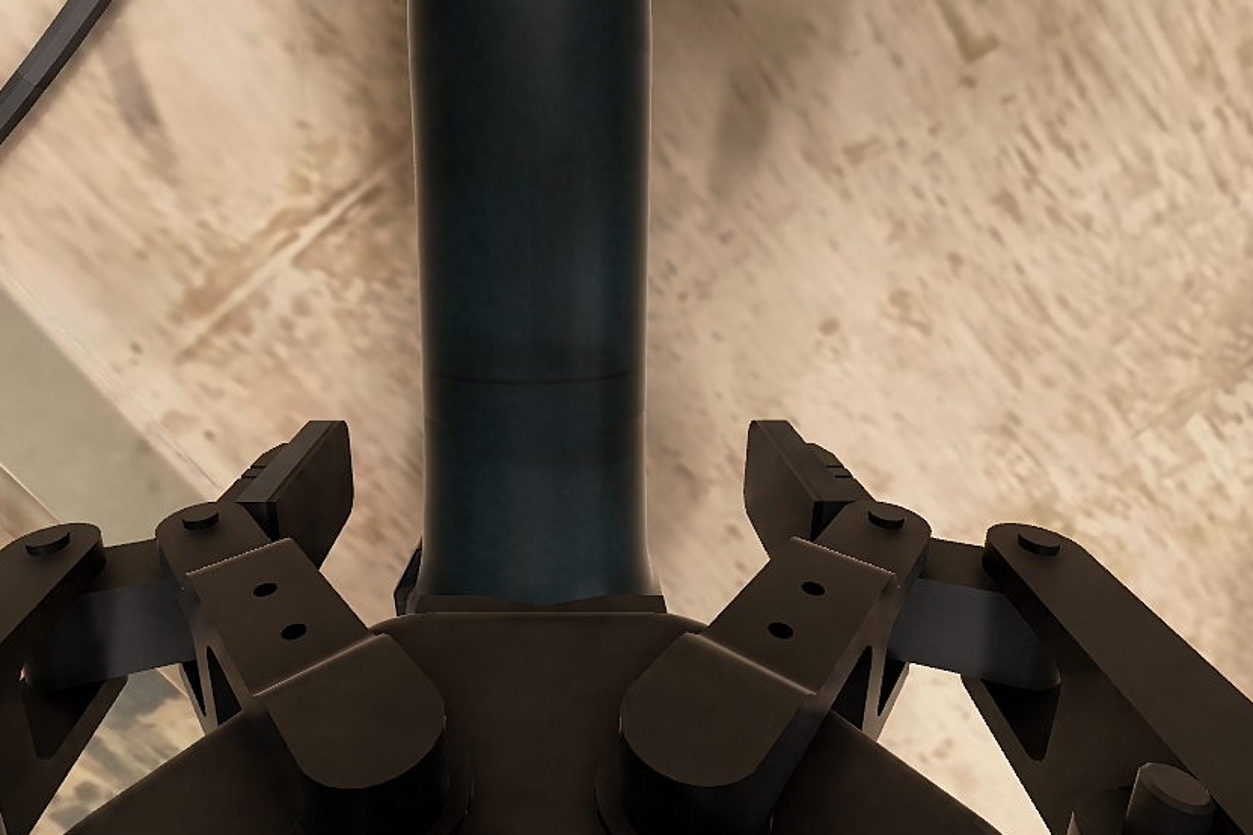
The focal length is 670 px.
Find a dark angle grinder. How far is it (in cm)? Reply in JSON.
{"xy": [495, 29], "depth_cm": 13.7}
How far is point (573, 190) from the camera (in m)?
0.144
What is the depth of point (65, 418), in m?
0.240
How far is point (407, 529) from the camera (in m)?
0.232
